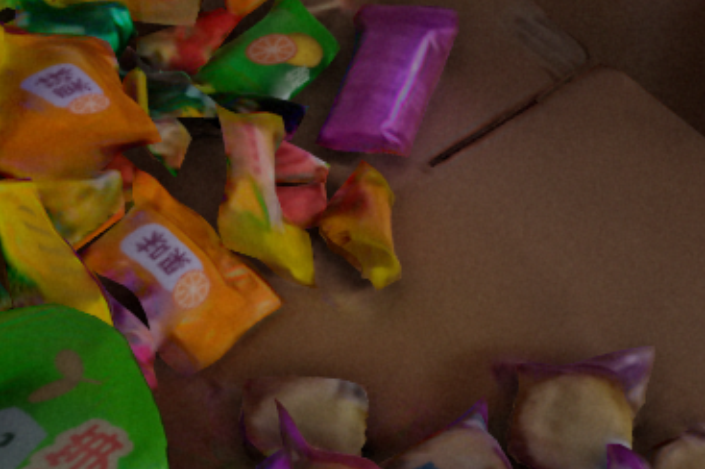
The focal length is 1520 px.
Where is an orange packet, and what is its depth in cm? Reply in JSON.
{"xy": [189, 271], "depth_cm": 55.4}
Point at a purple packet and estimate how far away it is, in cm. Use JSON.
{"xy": [379, 106], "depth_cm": 62.9}
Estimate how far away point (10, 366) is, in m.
0.502
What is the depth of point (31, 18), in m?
0.608
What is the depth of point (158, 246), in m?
0.555
